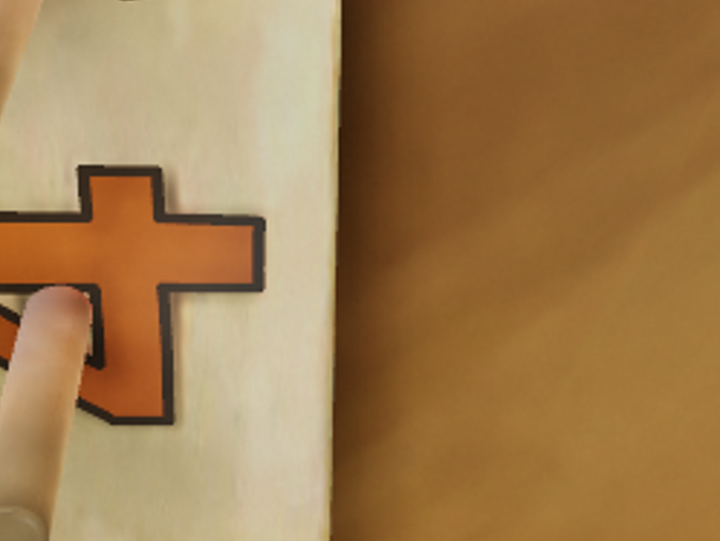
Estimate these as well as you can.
Query: From the camera, how far is the surface at <261, 47>?
Result: 181 mm
Query: From the camera, how far is the surface at <281, 30>?
Result: 180 mm
Query: From the camera, how far is the surface at <620, 354>?
Result: 211 mm
Query: From the camera, how far is the surface at <108, 36>?
Result: 180 mm
Query: From the camera, how far is the surface at <614, 536>?
Result: 222 mm
Query: From the camera, how far is the surface at <293, 507>?
Result: 205 mm
Query: Camera-to-surface at <195, 169> range?
Result: 187 mm
Query: Estimate the distance that separates the surface at <293, 507> and the surface at <281, 30>.
Result: 53 mm
